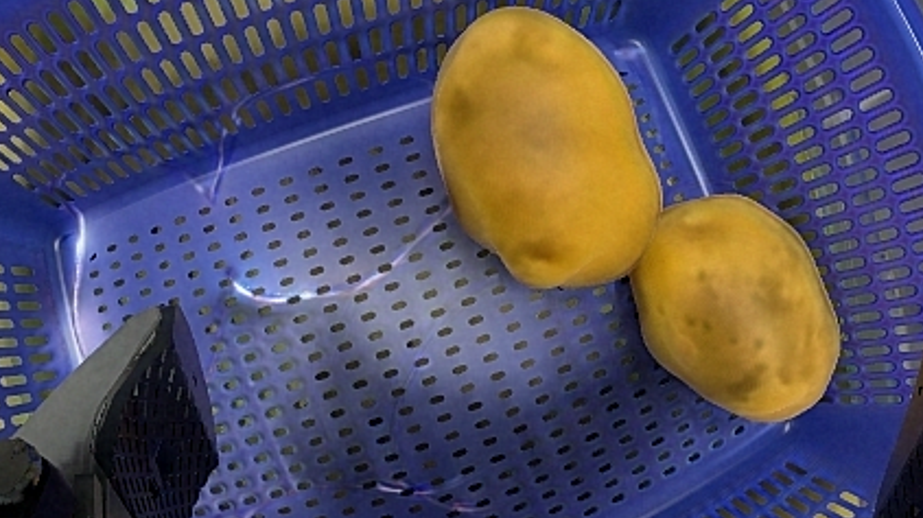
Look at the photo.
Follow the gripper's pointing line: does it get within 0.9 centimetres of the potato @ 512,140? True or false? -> false
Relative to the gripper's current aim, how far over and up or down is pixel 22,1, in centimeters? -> left by 13.2 centimetres; up by 6.4 centimetres
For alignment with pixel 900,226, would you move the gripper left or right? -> right
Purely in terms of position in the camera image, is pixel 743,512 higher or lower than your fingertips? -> lower
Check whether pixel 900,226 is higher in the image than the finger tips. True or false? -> true
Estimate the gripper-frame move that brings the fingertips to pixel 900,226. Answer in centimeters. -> right by 11.1 centimetres; down by 1.1 centimetres; forward by 5.9 centimetres
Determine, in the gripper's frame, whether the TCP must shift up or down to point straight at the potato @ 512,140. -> up
